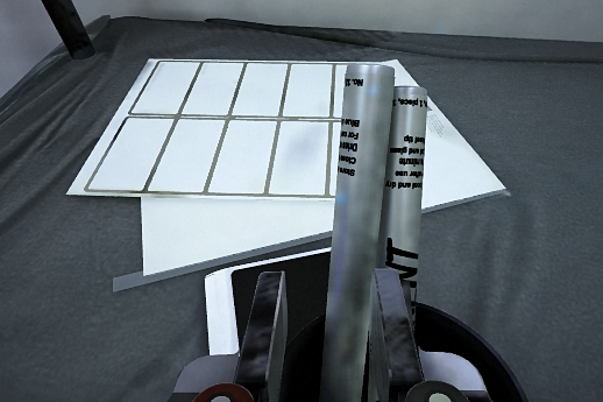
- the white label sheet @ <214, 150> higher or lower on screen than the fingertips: Higher.
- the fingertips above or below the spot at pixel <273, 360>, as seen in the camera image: Above.
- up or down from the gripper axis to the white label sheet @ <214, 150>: Down.
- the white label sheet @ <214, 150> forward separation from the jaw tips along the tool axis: 27 centimetres.
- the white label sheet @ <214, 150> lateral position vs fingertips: Left: 10 centimetres.
